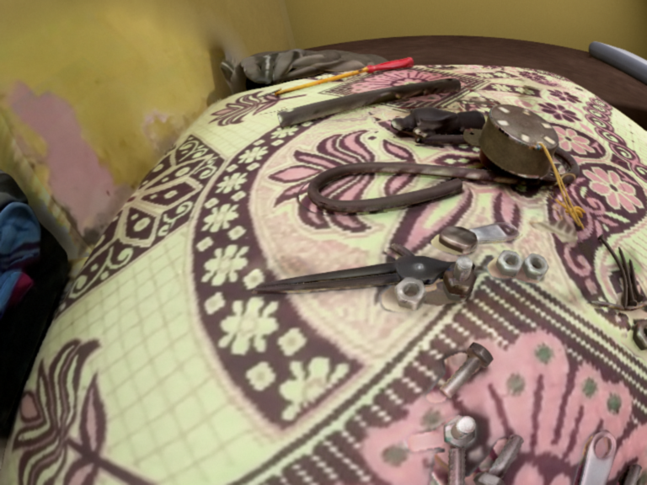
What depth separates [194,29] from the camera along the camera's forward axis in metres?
0.391

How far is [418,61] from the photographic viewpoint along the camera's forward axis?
648 mm

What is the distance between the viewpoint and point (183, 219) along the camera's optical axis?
0.211 meters

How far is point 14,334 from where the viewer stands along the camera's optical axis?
123 mm

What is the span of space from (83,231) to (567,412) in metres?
0.361

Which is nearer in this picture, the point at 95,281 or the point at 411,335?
the point at 411,335

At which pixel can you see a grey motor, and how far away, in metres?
(526, 130), 0.135 metres

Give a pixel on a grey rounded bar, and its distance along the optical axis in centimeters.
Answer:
(596,55), 72.0 centimeters

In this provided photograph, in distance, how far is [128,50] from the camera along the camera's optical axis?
253 millimetres

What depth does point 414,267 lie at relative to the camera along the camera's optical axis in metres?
0.131

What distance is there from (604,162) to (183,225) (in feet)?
1.173

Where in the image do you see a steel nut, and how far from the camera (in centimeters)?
(528,264), 11.5 centimeters

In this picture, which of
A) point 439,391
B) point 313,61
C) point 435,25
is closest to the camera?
point 439,391

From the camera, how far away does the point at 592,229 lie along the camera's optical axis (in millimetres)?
125

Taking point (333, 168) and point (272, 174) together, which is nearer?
point (333, 168)

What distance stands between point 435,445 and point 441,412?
1.3cm

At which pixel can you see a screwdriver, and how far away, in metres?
(408,61), 0.395 metres

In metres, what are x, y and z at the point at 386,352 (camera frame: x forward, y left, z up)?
(0.111, -0.025, -0.044)

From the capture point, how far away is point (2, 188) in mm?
131

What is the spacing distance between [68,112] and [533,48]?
1.434 metres

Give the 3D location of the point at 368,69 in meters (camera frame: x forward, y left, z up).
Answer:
(0.398, -0.070, 0.269)
